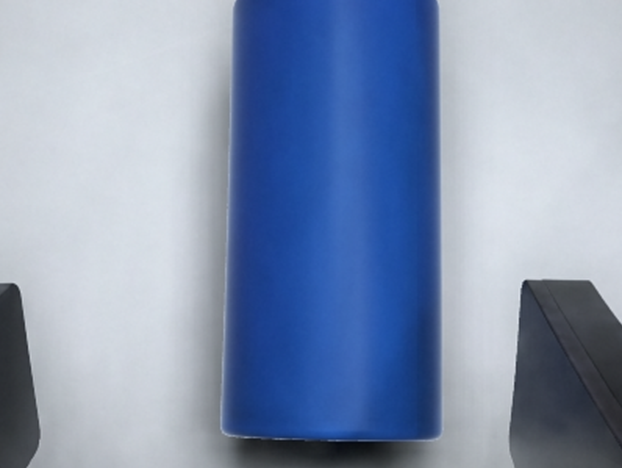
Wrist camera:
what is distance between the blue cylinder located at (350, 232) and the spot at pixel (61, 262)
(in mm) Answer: about 54 millimetres
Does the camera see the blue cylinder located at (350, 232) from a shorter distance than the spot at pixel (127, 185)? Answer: yep
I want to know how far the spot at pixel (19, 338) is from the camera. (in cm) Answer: about 9.1 centimetres
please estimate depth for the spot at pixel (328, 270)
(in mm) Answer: about 103 millimetres
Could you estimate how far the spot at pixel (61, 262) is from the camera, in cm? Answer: about 13.5 centimetres
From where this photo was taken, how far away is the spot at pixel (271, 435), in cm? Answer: about 10.2 centimetres
